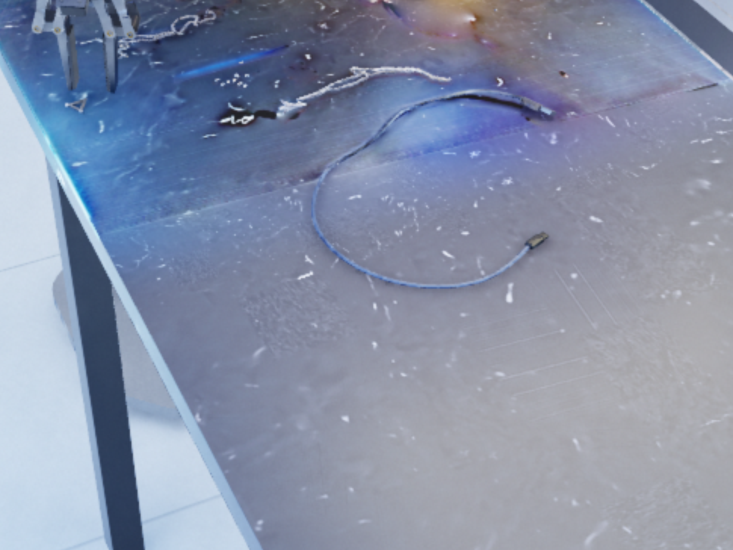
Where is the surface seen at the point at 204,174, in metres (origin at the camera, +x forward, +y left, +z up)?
(1.315, 0.152, 0.094)

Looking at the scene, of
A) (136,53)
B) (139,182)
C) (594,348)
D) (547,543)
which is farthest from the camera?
(136,53)

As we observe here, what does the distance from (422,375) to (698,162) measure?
1.314 feet

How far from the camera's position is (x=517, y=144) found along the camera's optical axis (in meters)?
1.36

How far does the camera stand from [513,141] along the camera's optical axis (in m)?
1.37

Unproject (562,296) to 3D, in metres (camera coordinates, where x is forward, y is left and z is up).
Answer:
(1.207, -0.169, -0.019)

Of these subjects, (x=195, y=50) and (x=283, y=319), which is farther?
(x=195, y=50)

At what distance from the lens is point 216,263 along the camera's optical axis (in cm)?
122.4

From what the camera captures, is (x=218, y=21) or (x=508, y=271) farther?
(x=218, y=21)

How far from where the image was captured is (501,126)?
1.39 meters

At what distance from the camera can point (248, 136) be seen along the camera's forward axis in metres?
1.36

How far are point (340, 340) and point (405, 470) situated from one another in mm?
146

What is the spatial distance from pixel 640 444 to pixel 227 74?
60.2cm

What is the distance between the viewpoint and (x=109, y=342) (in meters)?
1.85

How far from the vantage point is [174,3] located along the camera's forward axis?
153.3 centimetres

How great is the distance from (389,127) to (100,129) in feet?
0.92

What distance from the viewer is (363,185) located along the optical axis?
51.61 inches
